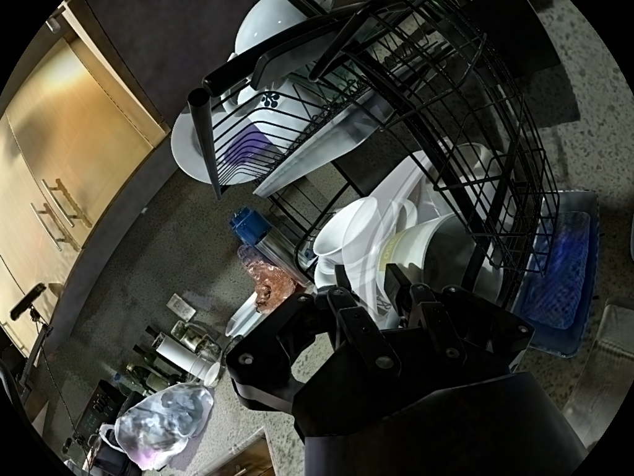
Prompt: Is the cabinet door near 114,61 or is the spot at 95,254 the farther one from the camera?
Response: the spot at 95,254

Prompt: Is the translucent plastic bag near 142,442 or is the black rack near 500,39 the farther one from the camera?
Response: the translucent plastic bag

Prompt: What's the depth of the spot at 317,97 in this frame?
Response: 24.9 cm

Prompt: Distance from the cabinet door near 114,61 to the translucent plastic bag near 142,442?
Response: 76.4 cm

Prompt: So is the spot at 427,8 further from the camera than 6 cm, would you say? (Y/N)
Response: Y

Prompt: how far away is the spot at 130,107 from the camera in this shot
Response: 45.7 cm

